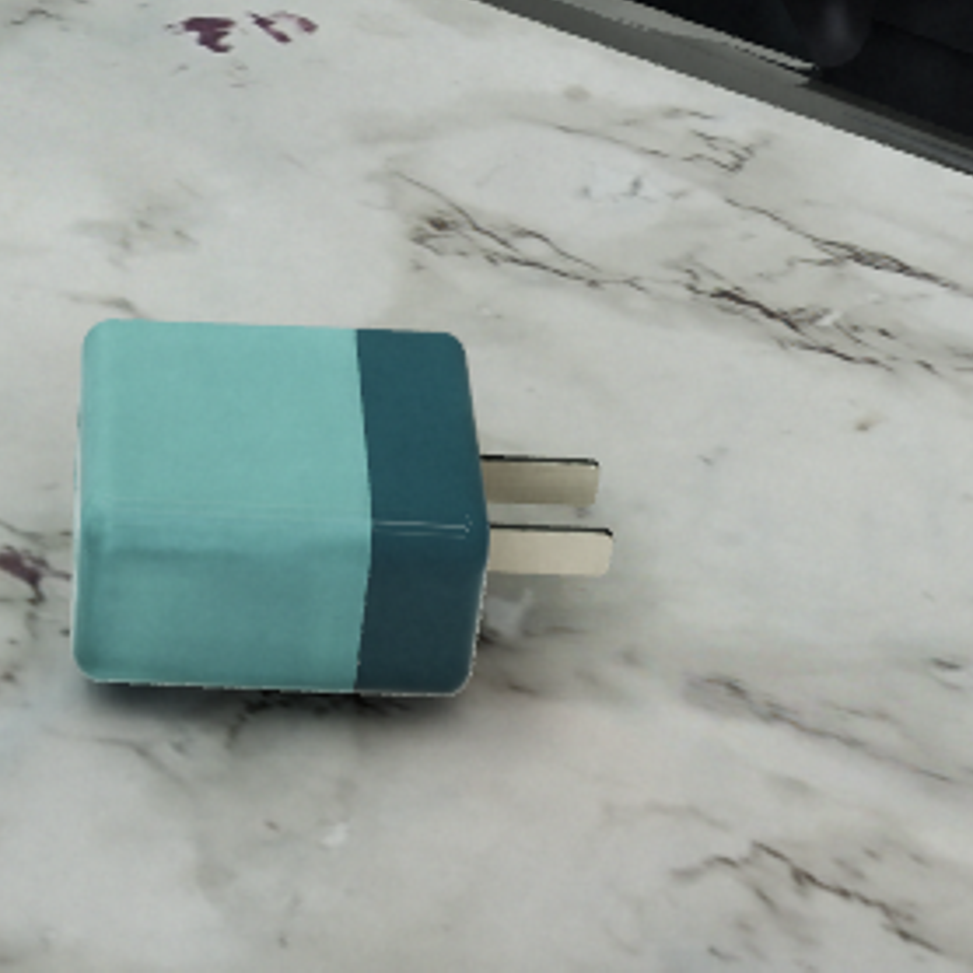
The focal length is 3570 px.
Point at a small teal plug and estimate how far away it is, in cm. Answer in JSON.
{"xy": [236, 526], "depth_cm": 39.3}
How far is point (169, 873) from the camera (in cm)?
38.5
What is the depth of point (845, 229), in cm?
49.5
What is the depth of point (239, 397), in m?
0.41
